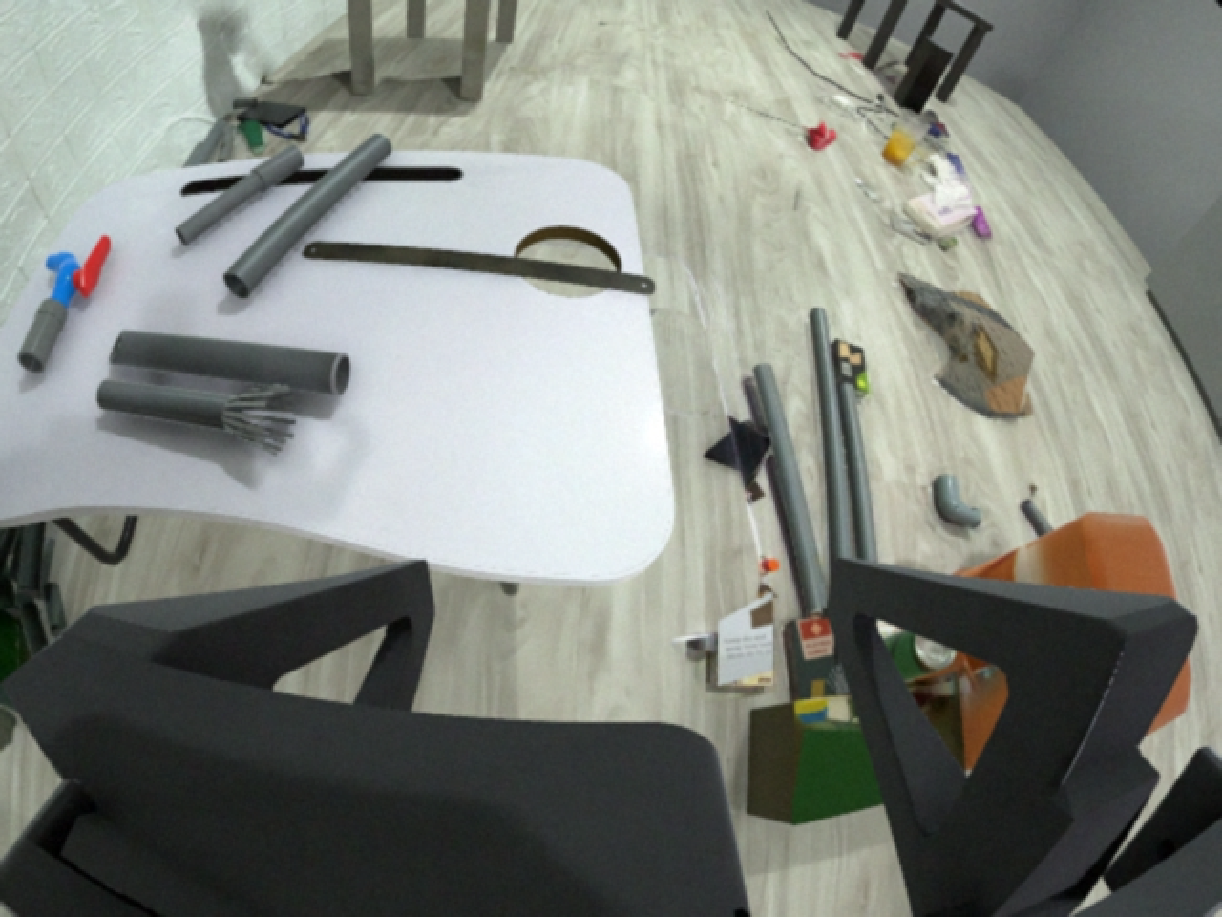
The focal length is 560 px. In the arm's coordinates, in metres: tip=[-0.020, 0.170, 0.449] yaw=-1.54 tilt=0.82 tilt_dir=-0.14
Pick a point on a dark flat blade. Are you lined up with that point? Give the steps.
Dark flat blade: pixel (333, 249)
Going straight down, the gripper lands at: (531, 703)
Error right in the image ≈ -0.198 m
Error up in the image ≈ 0.302 m
Image right, in the arm's axes = (cos(yaw), sin(yaw)) = (cos(-1.54), sin(-1.54)) = (0.031, -1.000)
Image up, in the arm's axes = (-sin(yaw), cos(yaw)) = (1.000, 0.031)
Move = error right × image right + error up × image up = -0.198 × (0.031, -1.000) + 0.302 × (1.000, 0.031) = (0.296, 0.207) m
Goal = tip + move = (-0.020, 0.170) + (0.296, 0.207) = (0.276, 0.377) m
Length of the move = √(0.296² + 0.207²) = 0.361 m
Lined up (within 0.02 m)? 0.361 ≥ 0.02, so no
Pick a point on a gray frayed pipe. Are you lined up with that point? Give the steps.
Gray frayed pipe: pixel (182, 402)
Going straight down, the gripper lands at: (531, 703)
Error right in the image ≈ -0.249 m
Error up in the image ≈ 0.132 m
Image right, in the arm's axes = (cos(yaw), sin(yaw)) = (cos(-1.54), sin(-1.54)) = (0.031, -1.000)
Image up, in the arm's axes = (-sin(yaw), cos(yaw)) = (1.000, 0.031)
Move = error right × image right + error up × image up = -0.249 × (0.031, -1.000) + 0.132 × (1.000, 0.031) = (0.124, 0.253) m
Goal = tip + move = (-0.020, 0.170) + (0.124, 0.253) = (0.104, 0.423) m
Length of the move = √(0.124² + 0.253²) = 0.282 m
Lined up (within 0.02 m)? 0.282 ≥ 0.02, so no
